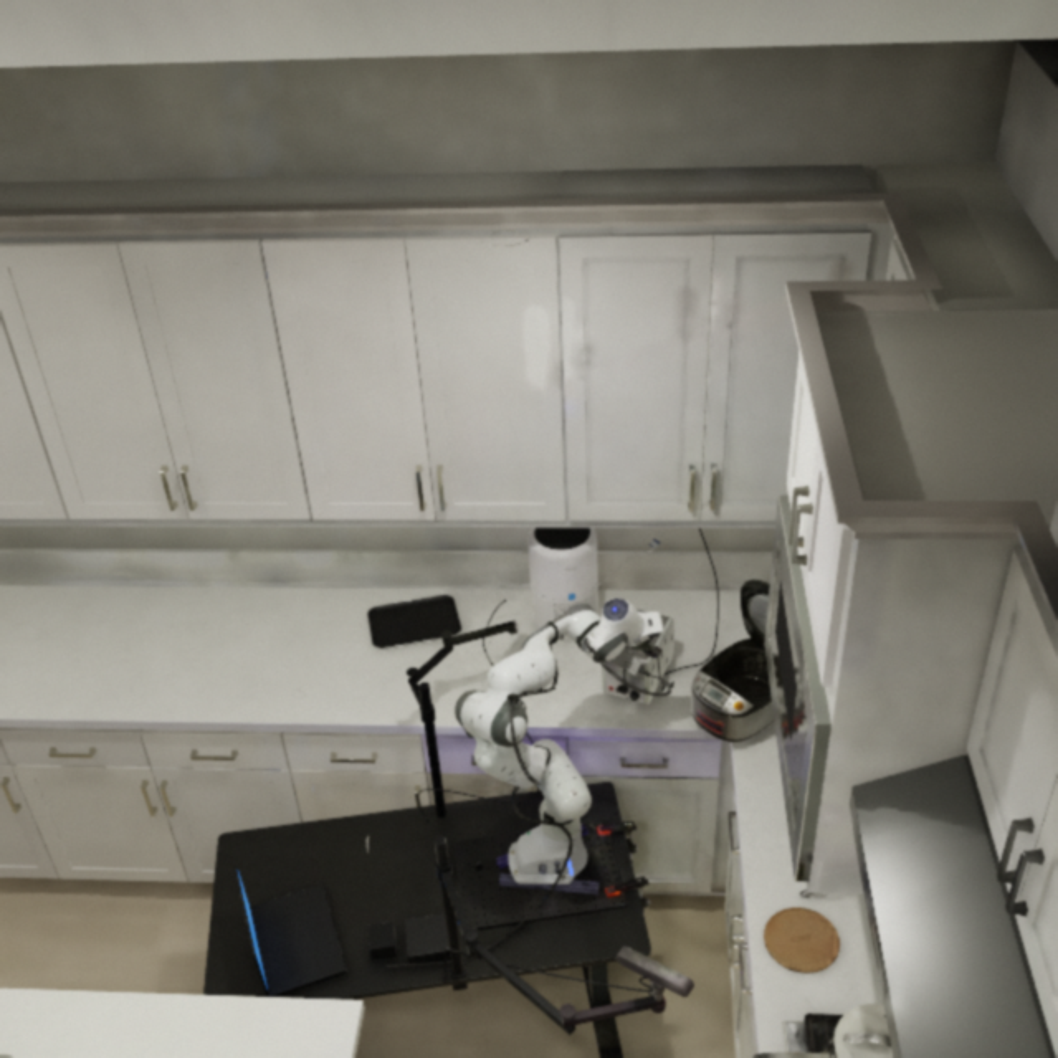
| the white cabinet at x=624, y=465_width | 1.3 ft |
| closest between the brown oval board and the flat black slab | the brown oval board |
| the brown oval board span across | 0.6 ft |
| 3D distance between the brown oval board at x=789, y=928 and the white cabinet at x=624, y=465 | 4.3 ft |
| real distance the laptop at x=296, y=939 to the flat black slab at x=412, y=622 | 3.7 ft |
